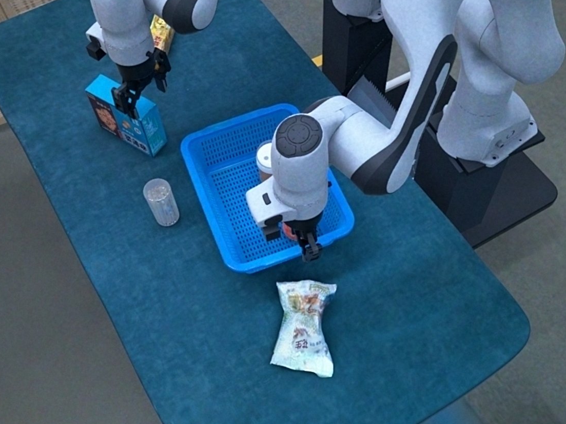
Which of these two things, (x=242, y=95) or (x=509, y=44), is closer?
(x=509, y=44)

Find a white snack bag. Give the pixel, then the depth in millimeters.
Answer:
(306, 327), 1307 millimeters

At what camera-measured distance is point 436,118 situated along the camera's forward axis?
5.282 feet

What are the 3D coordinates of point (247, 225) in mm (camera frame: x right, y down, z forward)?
(-76, 30, 1494)

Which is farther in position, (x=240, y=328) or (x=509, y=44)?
(x=240, y=328)

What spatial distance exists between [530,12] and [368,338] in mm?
658

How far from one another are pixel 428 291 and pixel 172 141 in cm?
67.0

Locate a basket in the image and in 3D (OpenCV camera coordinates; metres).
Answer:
(226, 236), at (-0.115, 0.050, 1.426)

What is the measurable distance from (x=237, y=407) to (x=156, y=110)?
651mm

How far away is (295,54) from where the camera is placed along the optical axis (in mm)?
1741

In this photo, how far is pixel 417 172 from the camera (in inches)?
69.34

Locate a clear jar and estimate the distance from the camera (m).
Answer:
(166, 208), 1.441 m

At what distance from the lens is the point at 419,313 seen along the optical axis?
1.39 metres

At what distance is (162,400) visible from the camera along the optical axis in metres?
1.31

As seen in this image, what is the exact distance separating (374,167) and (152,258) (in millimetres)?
626

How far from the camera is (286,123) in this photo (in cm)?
101.5

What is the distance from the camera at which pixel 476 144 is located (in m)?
1.51

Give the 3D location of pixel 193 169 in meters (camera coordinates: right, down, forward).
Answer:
(-0.187, -0.088, 1.449)

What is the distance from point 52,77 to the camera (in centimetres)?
173.0

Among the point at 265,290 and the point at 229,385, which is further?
the point at 265,290
